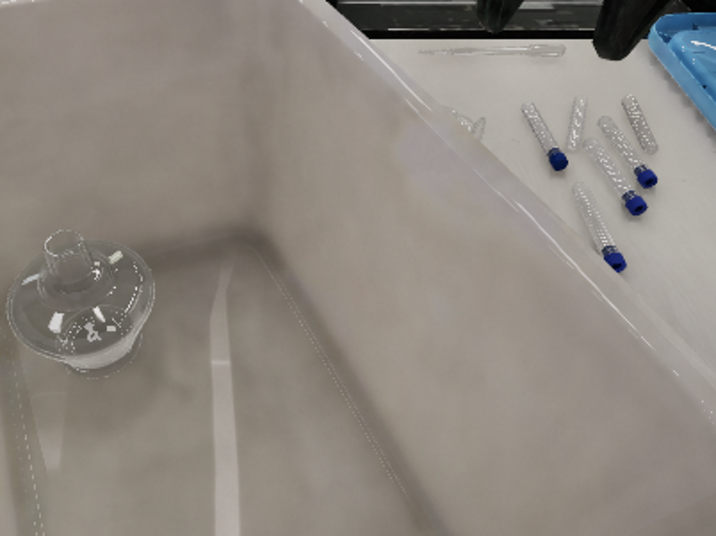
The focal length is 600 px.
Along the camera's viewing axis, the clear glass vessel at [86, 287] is 29.2cm out.
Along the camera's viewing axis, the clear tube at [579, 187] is 48.4cm out.
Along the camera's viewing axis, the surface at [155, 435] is 31.9cm out.
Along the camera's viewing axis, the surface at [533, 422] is 22.0cm out.
